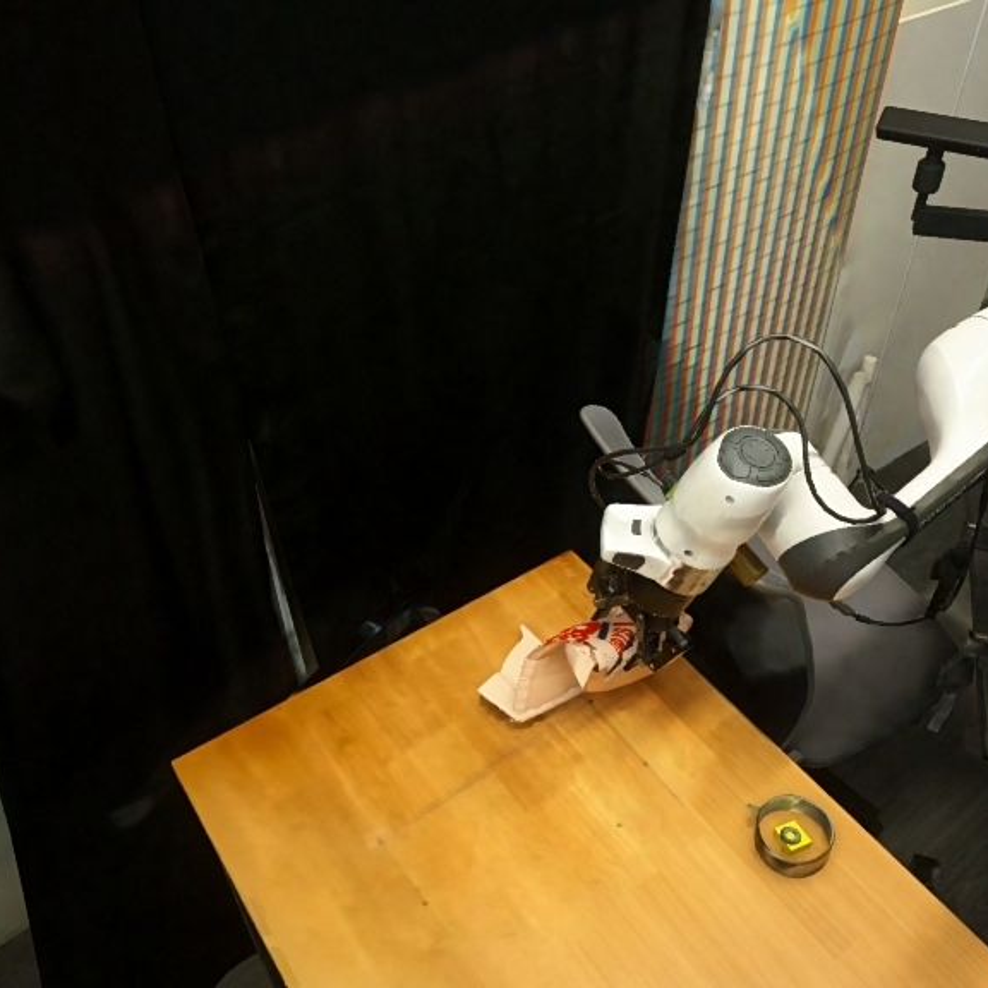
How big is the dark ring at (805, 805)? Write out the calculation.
Actual size ≈ 9.0 cm
Edges: (785, 794), (803, 877)
Apparent size = sqrt((803 - 785)^2 + (877 - 794)^2) = 85 px
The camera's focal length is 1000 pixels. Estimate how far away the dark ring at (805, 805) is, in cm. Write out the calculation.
Depth = focal length * actual size / apparent size = 1000 * 9.0 / 85 = 105.9 cm
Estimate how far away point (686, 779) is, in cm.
116.8
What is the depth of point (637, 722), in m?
1.226
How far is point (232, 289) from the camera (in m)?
1.146
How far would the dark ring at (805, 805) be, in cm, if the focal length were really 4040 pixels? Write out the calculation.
Depth = focal length * actual size / apparent size = 4040 * 9.0 / 85 = 427.8 cm
